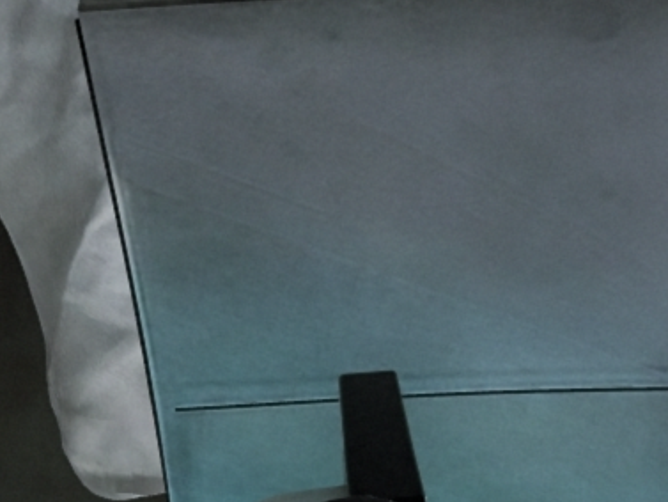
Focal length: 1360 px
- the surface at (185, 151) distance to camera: 17.3 cm
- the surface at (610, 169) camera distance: 17.7 cm
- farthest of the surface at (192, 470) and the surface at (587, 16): the surface at (192, 470)
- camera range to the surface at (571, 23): 16.5 cm
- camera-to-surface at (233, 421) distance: 19.8 cm
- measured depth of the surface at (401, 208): 18.0 cm
